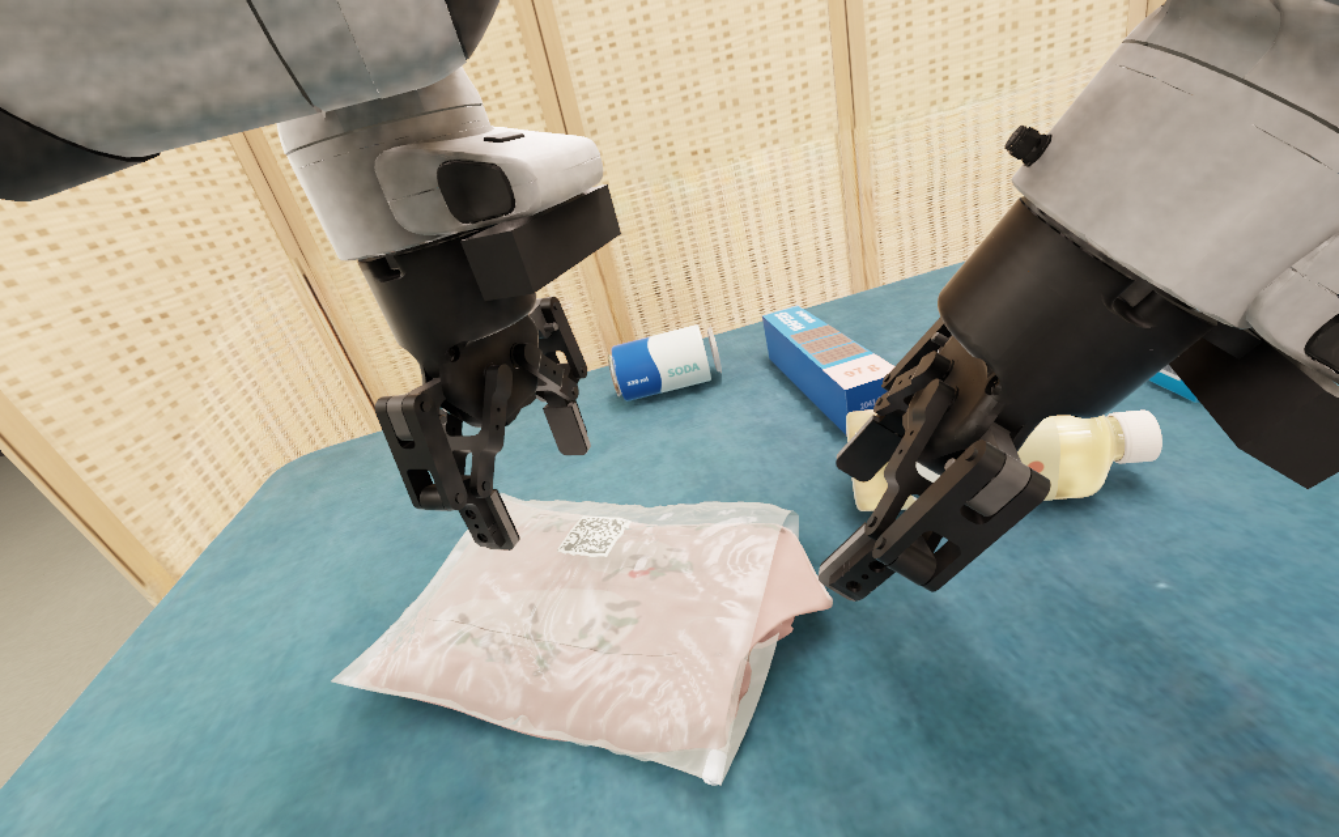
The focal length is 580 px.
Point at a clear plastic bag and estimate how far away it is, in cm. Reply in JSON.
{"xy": [674, 624], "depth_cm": 31.1}
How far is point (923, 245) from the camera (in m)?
1.146
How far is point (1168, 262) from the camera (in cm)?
16.2
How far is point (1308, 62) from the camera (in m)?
0.136
